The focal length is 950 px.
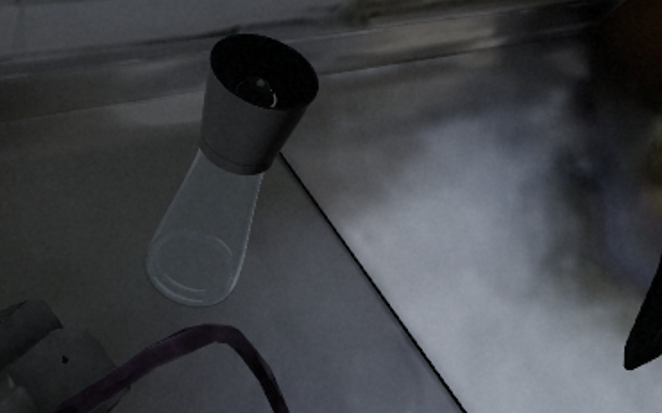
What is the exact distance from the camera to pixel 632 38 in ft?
3.331

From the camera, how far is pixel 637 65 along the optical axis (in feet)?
3.324

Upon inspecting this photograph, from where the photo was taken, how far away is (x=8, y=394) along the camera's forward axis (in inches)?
9.90

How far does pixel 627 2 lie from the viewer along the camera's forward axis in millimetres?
1016

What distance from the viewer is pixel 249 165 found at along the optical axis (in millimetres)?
539

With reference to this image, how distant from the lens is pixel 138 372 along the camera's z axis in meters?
0.262

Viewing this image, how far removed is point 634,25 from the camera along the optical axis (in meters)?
1.012
